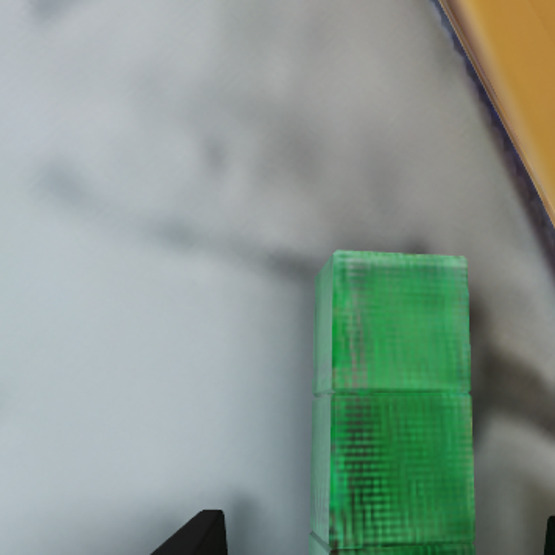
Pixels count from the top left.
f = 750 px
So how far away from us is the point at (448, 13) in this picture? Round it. 13 cm.
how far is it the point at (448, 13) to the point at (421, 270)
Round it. 5 cm.
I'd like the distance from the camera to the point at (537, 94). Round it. 12 cm.
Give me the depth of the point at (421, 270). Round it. 11 cm.
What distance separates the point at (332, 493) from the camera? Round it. 10 cm.
